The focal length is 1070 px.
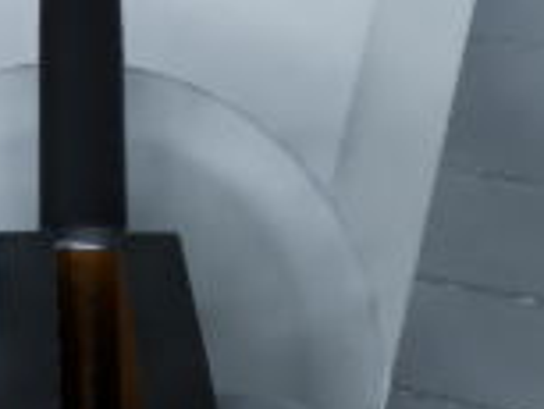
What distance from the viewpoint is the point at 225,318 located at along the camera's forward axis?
6.42 inches

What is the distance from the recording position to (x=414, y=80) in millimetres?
280

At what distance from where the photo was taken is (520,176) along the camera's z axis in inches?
14.35

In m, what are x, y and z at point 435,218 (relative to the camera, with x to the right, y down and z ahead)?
(0.051, 0.005, 0.367)

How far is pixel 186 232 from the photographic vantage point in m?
0.164

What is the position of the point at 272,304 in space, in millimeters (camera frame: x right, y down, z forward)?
(0, 15, 165)

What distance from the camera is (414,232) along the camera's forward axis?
27.2 centimetres

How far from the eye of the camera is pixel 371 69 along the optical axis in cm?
27.9

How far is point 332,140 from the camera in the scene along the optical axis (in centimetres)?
26.8

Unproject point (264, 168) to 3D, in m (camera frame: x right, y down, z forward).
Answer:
(-0.001, -0.005, 0.167)

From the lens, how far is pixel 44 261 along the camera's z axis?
4.68 inches

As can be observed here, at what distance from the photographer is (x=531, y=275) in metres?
0.357
